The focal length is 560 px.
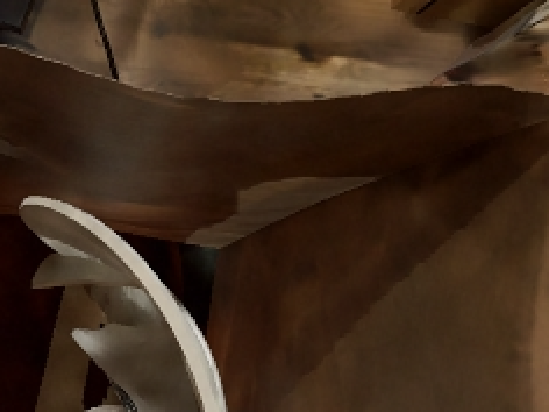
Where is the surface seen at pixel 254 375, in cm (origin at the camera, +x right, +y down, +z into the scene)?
(-1.4, 9.1, 30.6)

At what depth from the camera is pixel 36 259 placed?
423mm

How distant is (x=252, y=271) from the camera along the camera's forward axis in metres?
0.363

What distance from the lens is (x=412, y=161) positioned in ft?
0.605

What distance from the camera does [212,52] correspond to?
979 millimetres

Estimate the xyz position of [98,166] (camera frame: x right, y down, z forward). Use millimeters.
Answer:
(-59, -13, 180)

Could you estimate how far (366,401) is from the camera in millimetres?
186

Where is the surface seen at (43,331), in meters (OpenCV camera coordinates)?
(-0.183, 0.098, 0.419)

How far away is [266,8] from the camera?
3.354 feet

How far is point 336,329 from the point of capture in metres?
0.222

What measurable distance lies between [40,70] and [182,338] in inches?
2.21

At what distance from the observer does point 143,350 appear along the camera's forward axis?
0.564ft

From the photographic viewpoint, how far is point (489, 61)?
1003mm

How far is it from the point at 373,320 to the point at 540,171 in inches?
3.08
